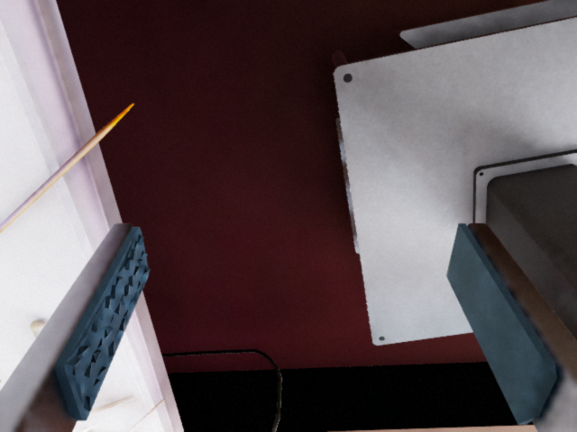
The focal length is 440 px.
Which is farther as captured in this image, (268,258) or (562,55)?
(268,258)

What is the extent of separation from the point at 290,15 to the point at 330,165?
12.87 inches

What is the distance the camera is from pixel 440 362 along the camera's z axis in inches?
53.10

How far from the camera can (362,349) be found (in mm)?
1320

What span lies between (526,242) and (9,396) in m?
0.636

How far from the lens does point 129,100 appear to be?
0.935 metres

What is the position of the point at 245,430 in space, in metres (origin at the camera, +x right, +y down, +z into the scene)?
(-0.116, 0.584, 1.201)

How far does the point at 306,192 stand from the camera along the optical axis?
1.048 metres

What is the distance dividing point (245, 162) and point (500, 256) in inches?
35.95

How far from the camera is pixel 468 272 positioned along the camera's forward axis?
125 mm

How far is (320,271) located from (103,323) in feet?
3.536

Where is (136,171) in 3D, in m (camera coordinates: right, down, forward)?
(-0.350, -0.103, 1.020)

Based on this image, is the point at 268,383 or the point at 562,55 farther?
the point at 268,383

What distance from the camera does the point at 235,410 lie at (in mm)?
1255

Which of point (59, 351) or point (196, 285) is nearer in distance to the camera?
point (59, 351)

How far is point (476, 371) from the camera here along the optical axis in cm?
132.8

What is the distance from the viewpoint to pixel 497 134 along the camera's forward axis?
0.676 m

